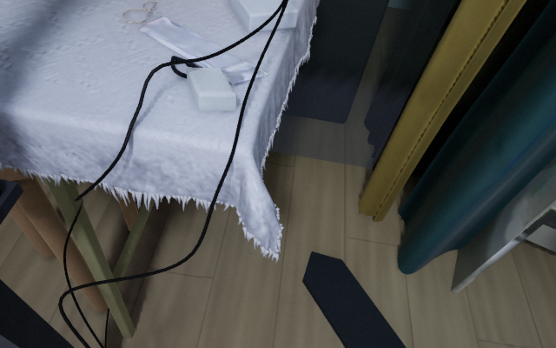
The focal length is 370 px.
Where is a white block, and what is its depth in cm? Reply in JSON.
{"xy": [208, 97], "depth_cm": 39.9}
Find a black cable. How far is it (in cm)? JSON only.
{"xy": [102, 176], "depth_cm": 38.2}
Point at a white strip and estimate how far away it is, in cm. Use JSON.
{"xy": [198, 44], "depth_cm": 48.5}
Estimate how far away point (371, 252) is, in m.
1.184
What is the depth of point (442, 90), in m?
0.837
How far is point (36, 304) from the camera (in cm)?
96.5
